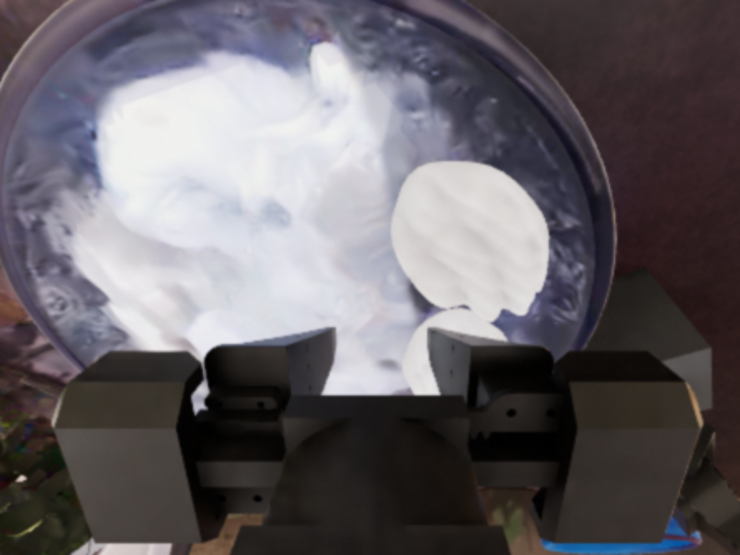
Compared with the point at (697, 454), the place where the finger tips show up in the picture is higher.
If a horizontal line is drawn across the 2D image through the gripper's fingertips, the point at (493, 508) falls below it.
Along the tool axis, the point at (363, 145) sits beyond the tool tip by 9.0 cm.
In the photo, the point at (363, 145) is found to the left of the gripper.
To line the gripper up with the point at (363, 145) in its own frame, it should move 1.3 cm left and 9.2 cm up.
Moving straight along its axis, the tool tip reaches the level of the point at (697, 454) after 15.8 cm.
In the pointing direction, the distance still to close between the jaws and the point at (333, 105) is 8.7 cm.
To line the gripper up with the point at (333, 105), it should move 3.1 cm left and 11.5 cm up.
